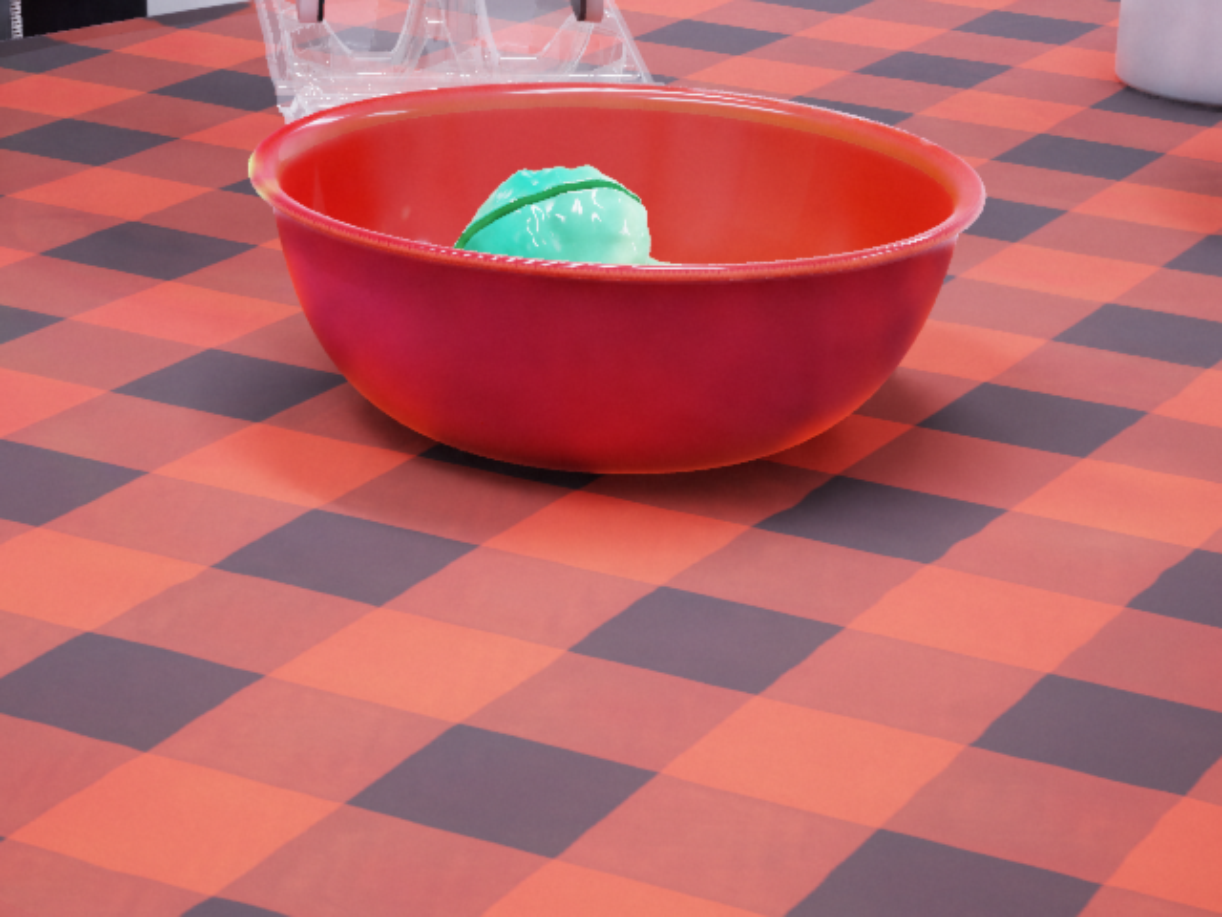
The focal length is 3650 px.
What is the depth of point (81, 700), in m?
0.652
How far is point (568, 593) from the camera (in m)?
0.713
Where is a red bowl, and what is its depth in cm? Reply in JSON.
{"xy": [600, 384], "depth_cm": 74.7}
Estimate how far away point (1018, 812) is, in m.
0.622
